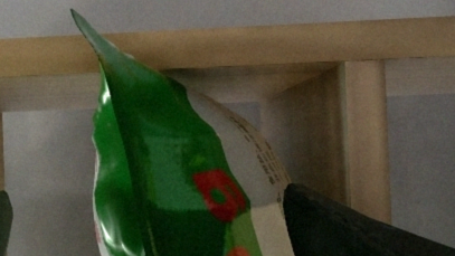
What's the left-right separation from the fingertips to the spot at pixel (28, 57)? -> 4.2 centimeters left
Check whether the end effector's approach axis comes within 3 centimeters of the spot at pixel (371, 130). Answer yes or no. -> no
